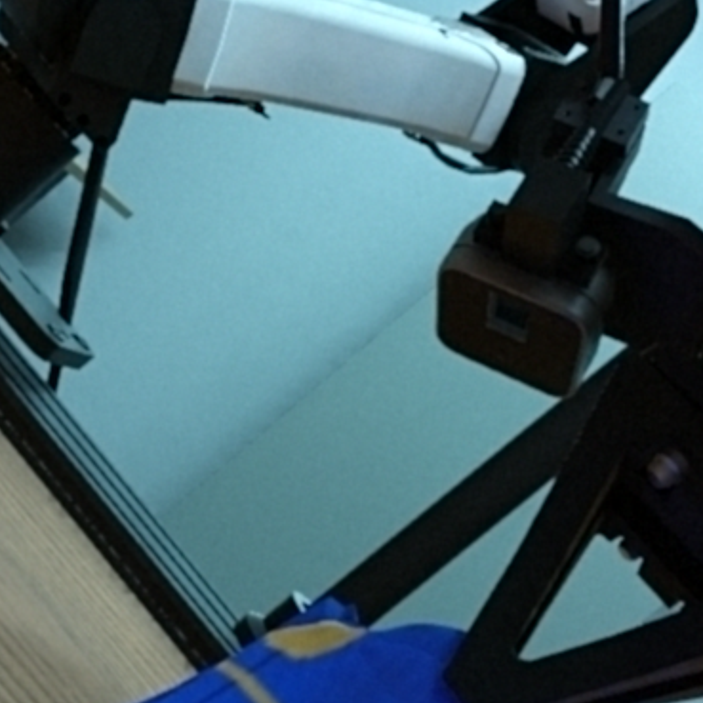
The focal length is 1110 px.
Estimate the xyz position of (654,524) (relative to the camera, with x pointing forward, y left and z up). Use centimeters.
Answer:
(26.2, -7.1, -4.1)

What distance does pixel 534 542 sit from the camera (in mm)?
236

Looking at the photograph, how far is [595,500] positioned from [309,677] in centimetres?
7.2

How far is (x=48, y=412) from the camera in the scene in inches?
18.93

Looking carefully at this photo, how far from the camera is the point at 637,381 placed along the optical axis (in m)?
0.241

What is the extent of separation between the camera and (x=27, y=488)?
434mm

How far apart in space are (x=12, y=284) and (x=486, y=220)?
26.1 centimetres

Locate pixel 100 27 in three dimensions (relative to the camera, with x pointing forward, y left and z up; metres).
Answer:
(0.449, 0.100, 0.128)

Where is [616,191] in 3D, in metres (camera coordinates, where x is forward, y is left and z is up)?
(0.288, -0.066, 0.040)

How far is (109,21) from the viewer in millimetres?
450

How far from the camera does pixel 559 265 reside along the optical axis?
0.272 metres

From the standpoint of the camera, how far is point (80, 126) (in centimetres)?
47.6

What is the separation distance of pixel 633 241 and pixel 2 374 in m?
0.286

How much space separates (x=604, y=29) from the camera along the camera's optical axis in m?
0.277

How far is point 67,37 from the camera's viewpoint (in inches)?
17.84

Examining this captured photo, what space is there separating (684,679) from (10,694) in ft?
0.569

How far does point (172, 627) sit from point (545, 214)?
0.872ft
